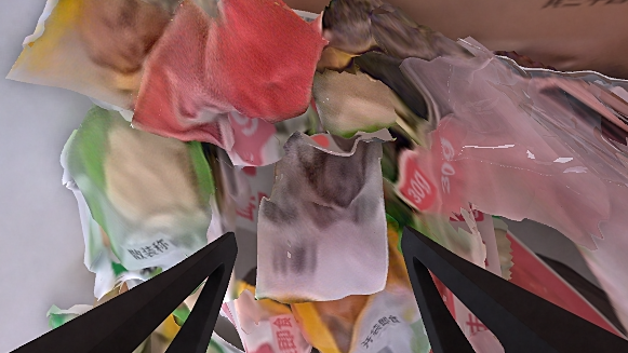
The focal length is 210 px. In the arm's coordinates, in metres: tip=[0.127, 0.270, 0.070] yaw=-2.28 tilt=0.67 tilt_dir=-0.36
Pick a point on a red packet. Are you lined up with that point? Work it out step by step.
Red packet: at (245, 57)
Going straight down, the gripper lands at: (323, 235)
Gap right in the picture ≈ -0.040 m
Gap up in the picture ≈ 0.104 m
Picture right, in the arm's axes = (cos(yaw), sin(yaw)) = (cos(-2.28), sin(-2.28)) = (-0.651, -0.759)
Picture up, in the arm's axes = (-sin(yaw), cos(yaw)) = (0.759, -0.651)
Move = gap right · picture right + gap up · picture up = -0.040 · (-0.651, -0.759) + 0.104 · (0.759, -0.651) = (0.105, -0.037) m
New position = tip + move = (0.127, 0.270) + (0.105, -0.037) = (0.232, 0.233) m
Length of the move = √(0.105² + (-0.037)²) = 0.111 m
Lined up (within 0.02 m)? 0.111 ≥ 0.02, so no
